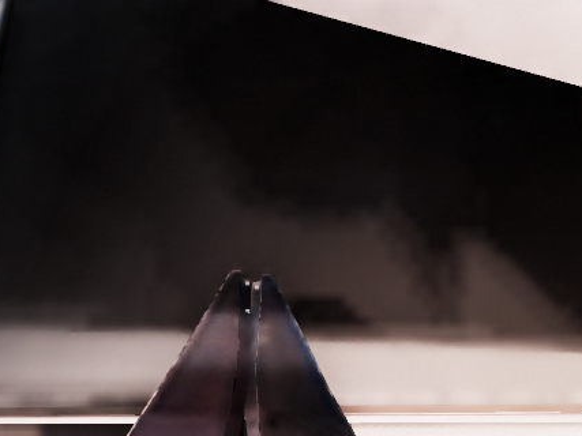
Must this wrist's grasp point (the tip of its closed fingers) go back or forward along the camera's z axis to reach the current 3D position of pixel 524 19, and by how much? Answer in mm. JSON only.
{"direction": "back", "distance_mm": 63}

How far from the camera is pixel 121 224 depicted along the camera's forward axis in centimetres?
10.1

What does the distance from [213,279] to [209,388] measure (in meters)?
0.032

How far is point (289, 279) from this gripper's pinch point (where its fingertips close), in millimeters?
10

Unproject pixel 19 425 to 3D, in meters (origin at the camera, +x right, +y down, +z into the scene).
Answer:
(-0.040, 0.031, 0.104)

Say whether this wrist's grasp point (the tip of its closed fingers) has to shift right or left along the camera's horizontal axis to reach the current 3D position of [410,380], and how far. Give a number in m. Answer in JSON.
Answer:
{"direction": "right", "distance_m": 0.020}

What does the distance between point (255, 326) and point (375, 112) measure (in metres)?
0.046

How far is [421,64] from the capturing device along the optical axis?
0.114 metres

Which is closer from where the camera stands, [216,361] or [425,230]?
[216,361]

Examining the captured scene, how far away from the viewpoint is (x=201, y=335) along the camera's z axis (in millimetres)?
74

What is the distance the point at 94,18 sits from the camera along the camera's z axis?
118mm

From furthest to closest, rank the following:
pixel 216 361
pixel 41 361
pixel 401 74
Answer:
1. pixel 401 74
2. pixel 41 361
3. pixel 216 361

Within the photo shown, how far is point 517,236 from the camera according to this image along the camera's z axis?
0.330 feet

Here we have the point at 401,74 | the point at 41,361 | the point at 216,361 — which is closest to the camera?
the point at 216,361

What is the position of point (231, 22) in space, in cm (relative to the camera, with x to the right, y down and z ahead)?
(-1.0, -3.3, 11.8)

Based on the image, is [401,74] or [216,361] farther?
[401,74]

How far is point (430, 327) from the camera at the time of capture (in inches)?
3.72

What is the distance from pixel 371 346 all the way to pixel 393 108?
3.8 centimetres

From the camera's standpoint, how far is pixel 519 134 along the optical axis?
0.108 meters

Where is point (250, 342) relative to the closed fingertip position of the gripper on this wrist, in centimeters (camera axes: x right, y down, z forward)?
(0.1, 0.2, -1.5)

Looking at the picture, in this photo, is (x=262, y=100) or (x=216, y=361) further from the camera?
(x=262, y=100)

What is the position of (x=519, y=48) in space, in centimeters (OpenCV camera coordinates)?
(0.9, -0.7, 2.8)

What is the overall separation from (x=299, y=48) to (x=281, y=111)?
0.013 metres

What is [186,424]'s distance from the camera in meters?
0.063

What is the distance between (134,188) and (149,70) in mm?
22

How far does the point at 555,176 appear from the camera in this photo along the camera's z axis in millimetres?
105

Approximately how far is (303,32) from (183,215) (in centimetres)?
3.8
